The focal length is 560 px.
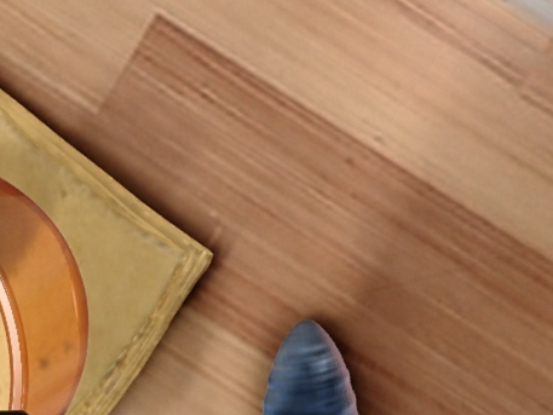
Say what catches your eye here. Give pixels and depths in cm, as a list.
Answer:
- clear orange pot (22, 235): 12.1 cm

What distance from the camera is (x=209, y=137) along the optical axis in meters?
0.146

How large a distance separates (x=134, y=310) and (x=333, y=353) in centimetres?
5.0

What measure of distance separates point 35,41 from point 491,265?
0.132 meters

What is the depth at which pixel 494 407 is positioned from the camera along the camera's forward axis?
14.4 cm

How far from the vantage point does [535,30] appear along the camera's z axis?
13.8 centimetres

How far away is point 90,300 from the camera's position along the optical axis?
0.141 m

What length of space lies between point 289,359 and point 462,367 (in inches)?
1.80

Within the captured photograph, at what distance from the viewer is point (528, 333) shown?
0.142 meters

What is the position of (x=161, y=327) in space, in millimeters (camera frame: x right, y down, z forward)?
(-29, 31, 147)

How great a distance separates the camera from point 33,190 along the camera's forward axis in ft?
0.461

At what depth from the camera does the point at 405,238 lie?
14.4cm

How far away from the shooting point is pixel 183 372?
0.150m

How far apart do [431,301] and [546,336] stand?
0.102 ft

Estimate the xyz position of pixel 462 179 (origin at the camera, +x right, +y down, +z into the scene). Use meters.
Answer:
(0.048, -0.007, 0.142)
